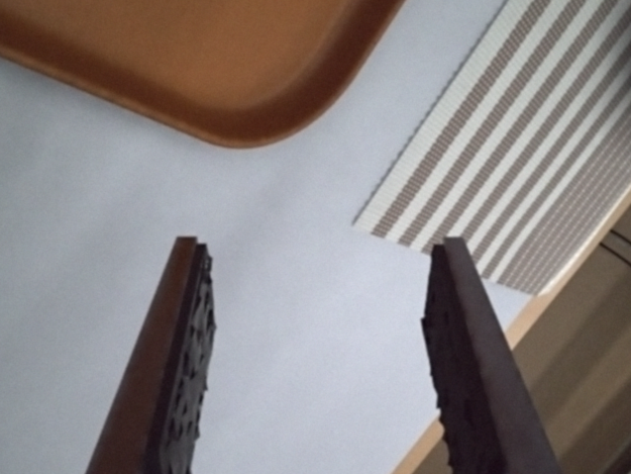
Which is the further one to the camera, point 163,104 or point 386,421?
point 386,421

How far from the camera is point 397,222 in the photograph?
0.289 m

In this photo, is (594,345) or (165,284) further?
(594,345)

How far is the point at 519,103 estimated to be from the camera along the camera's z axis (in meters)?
0.296

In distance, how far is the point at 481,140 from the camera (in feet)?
0.964

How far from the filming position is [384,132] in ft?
0.823

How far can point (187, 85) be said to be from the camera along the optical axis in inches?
7.10

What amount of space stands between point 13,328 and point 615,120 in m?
0.309

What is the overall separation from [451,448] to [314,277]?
0.164m

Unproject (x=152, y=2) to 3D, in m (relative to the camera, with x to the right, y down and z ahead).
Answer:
(-0.038, -0.054, 0.161)

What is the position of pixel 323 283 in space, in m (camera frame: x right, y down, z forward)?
(0.003, 0.019, 0.284)

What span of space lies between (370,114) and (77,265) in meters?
0.109

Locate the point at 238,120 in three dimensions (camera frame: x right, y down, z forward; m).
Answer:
(-0.021, -0.032, 0.194)

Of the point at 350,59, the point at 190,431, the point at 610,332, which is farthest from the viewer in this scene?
the point at 610,332

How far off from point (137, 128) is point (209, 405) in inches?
5.50

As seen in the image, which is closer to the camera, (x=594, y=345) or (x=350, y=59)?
(x=350, y=59)

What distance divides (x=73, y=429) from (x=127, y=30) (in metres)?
0.142

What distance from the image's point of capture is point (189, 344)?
4.47 inches

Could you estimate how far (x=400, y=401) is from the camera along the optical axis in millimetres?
410

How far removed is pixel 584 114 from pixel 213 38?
0.225m

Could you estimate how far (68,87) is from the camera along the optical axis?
6.43 inches

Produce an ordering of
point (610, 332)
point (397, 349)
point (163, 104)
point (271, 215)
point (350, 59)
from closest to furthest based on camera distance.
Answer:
point (163, 104) → point (350, 59) → point (271, 215) → point (397, 349) → point (610, 332)

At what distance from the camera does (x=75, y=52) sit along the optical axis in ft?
0.504
